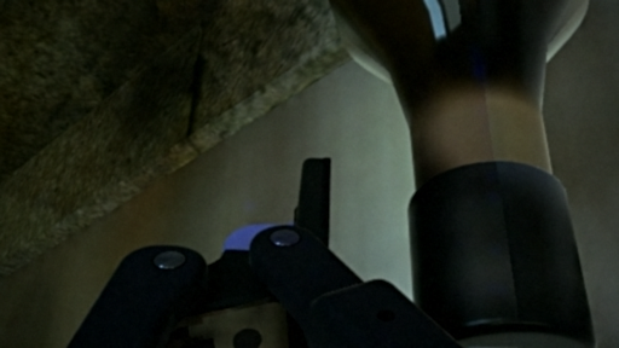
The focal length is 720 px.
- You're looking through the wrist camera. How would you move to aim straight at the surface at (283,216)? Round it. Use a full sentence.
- For a straight-on approach to the surface at (283,216), shift the end effector 6 cm left and 9 cm down.
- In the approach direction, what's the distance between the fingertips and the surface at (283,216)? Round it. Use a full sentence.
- To be level with the surface at (283,216), the gripper must still advance 15 cm.
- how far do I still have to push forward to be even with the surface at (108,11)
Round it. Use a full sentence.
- The forward distance from the fingertips along the gripper's axis to the surface at (108,11) is 31 cm.
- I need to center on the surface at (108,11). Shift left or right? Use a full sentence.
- To line up with the surface at (108,11), the gripper must shift left.
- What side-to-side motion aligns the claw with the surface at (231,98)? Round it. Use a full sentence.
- Taken left-right from the claw, the surface at (231,98) is located 9 cm left.
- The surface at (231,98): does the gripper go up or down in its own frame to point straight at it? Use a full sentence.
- In the gripper's own frame, the vertical direction toward the surface at (231,98) is down.
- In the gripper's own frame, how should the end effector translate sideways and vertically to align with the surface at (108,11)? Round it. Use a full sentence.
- The sideways and vertical offset from the gripper's axis to the surface at (108,11) is 18 cm left and 3 cm down.
